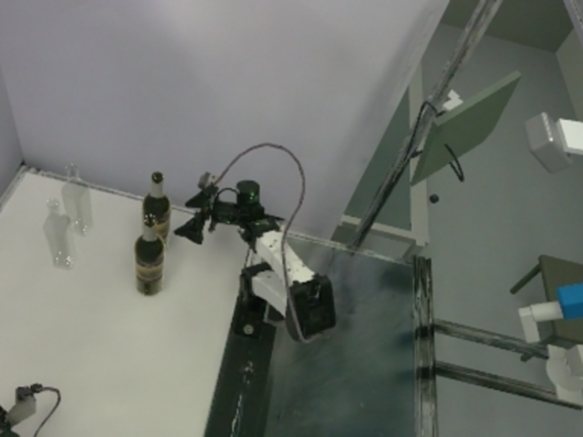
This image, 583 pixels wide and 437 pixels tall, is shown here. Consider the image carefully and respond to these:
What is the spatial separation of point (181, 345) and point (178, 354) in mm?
25

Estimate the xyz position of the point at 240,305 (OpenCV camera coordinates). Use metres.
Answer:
(-0.138, 0.235, 1.392)

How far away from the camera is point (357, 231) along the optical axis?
1577 millimetres

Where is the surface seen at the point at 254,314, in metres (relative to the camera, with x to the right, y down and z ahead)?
(-0.100, 0.258, 1.385)

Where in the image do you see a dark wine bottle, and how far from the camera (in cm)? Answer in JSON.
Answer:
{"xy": [154, 273], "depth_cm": 127.5}

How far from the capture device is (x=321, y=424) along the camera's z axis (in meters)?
1.261

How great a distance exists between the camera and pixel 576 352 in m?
1.425

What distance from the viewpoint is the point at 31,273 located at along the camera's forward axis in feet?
4.333

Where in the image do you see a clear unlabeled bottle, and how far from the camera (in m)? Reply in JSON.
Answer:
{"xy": [64, 240], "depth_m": 1.239}

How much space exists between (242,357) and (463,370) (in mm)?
614

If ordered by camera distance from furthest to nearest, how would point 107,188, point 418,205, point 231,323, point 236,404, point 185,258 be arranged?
point 418,205 > point 107,188 > point 185,258 > point 231,323 > point 236,404

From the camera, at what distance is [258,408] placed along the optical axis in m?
1.245

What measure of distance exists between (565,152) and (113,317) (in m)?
1.120

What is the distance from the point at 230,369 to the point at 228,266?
0.304 metres

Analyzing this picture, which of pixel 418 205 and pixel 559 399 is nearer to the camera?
pixel 559 399

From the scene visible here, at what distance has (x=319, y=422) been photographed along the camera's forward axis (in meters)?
1.263

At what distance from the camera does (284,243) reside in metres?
1.179

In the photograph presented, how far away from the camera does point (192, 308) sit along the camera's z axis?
136.7cm

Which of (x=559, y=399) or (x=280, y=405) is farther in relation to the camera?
(x=559, y=399)
